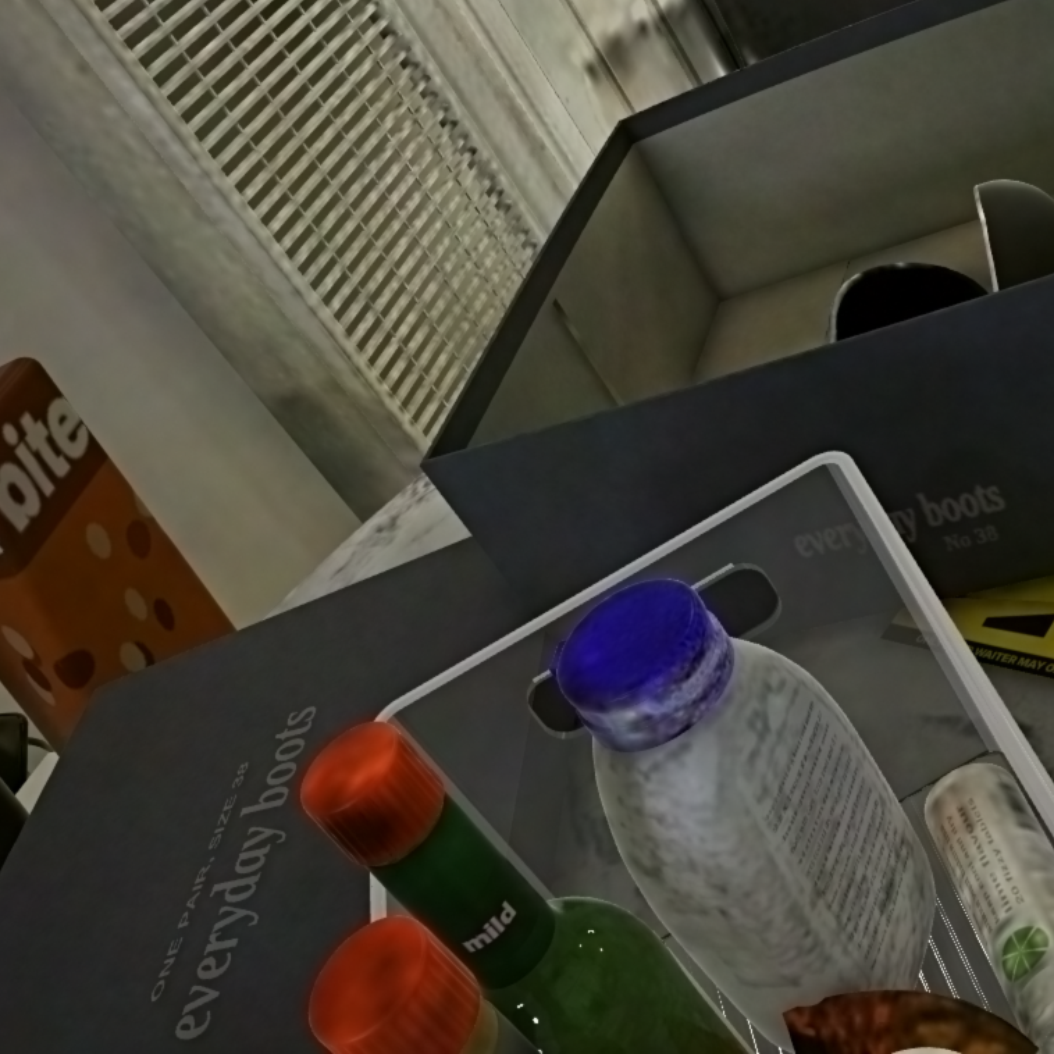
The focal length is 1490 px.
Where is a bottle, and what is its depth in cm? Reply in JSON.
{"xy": [714, 825], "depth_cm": 35.0}
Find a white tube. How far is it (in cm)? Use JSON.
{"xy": [1047, 919], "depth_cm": 37.3}
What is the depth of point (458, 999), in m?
0.247
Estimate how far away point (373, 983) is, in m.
0.244
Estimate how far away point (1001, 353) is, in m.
0.456
